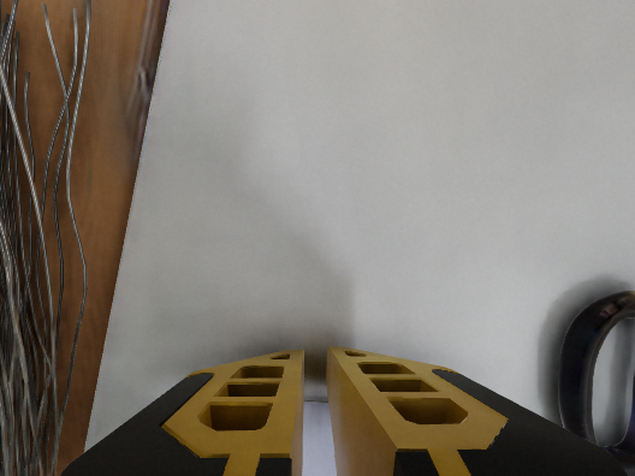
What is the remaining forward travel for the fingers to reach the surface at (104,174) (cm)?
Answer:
About 0.8 centimeters along the axis.
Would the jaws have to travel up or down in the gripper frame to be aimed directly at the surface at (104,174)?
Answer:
For pointing at the surface at (104,174), the required vertical shift in the gripper's own frame is up.
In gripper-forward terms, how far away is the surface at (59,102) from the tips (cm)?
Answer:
About 0.9 centimeters along the axis.
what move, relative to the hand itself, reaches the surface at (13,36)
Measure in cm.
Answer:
Move the gripper 8.1 centimeters left, 9.6 centimeters up and 0.7 centimeters forward.
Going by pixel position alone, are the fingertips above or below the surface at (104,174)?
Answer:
In the photo, the fingertips are below the surface at (104,174).
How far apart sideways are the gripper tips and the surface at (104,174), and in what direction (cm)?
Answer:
Close to 6.4 centimeters left.
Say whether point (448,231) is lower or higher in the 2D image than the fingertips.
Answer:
In the 2D image, point (448,231) appears higher than the fingertips.
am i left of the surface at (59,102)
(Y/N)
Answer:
N
